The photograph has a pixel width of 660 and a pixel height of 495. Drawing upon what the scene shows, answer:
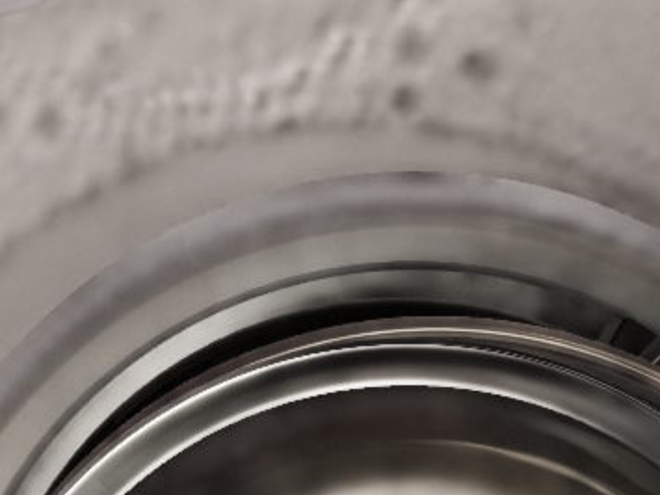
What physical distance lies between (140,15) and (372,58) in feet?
0.099

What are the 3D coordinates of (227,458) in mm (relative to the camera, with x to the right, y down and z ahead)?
(-10, 20, 162)

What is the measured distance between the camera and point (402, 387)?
163 millimetres

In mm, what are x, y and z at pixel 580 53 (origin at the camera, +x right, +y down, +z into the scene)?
(32, -25, 213)

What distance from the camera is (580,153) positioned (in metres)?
0.213

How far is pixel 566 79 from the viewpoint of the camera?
21.3cm

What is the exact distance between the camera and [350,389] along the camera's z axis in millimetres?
163

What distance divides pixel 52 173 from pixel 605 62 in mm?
72

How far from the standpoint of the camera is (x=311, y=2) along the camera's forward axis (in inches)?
8.42

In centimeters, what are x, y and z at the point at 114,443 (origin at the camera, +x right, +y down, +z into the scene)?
(-2.1, 1.9, 16.5)

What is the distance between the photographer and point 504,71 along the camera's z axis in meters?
0.213

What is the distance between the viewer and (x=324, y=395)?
0.163m

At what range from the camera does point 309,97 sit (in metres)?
0.214

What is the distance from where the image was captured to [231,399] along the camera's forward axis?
6.46 inches
